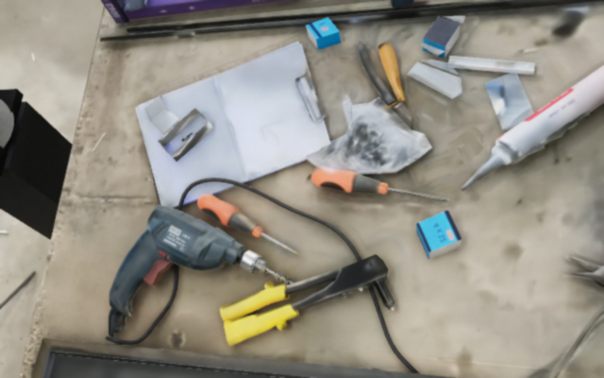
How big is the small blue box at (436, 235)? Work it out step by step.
True size: about 5.5 cm
Edges: (421, 242), (456, 227)
Size in pixels = sqrt((456 - 421)^2 + (242 - 227)^2) = 38 px
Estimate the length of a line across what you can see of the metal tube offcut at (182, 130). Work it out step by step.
True size: about 4.8 cm
Edges: (176, 123), (195, 145)
Size in pixels = sqrt((195 - 176)^2 + (145 - 123)^2) = 29 px
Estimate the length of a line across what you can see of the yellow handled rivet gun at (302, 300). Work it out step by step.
True size: about 24.3 cm
Edges: (221, 318), (384, 282)
Size in pixels = sqrt((384 - 221)^2 + (318 - 282)^2) = 167 px
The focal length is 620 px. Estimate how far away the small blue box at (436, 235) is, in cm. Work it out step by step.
Distance = focal length * true size / size in pixels = 620 * 5.5 / 38 = 89.7 cm
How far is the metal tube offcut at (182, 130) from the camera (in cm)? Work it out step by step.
Distance = focal length * true size / size in pixels = 620 * 4.8 / 29 = 102.6 cm
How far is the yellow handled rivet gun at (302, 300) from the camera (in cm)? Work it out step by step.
Distance = focal length * true size / size in pixels = 620 * 24.3 / 167 = 90.2 cm
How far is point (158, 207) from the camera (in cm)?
95.3
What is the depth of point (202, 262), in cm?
91.5
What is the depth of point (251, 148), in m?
1.02
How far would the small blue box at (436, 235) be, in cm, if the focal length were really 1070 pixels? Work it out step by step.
Distance = focal length * true size / size in pixels = 1070 * 5.5 / 38 = 154.9 cm
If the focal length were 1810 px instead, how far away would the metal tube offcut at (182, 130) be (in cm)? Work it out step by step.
Distance = focal length * true size / size in pixels = 1810 * 4.8 / 29 = 299.6 cm
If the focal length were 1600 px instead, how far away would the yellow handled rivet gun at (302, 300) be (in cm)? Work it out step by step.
Distance = focal length * true size / size in pixels = 1600 * 24.3 / 167 = 232.8 cm
